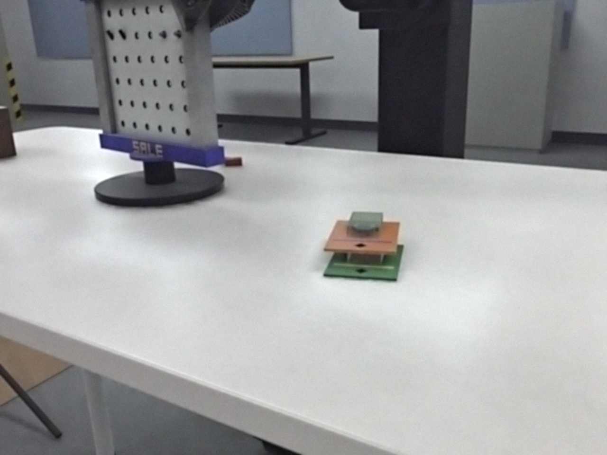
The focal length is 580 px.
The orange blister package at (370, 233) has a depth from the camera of 45.6 centimeters.
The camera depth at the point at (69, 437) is 148.9 centimeters.
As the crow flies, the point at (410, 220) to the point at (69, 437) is 129.1 centimeters.
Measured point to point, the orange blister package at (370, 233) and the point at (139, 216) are 25.7 centimeters apart.
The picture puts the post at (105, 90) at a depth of 69.5 centimeters.
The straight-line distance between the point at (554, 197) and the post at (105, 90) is 52.4 centimeters.
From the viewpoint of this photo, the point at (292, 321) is 36.4 centimeters away.
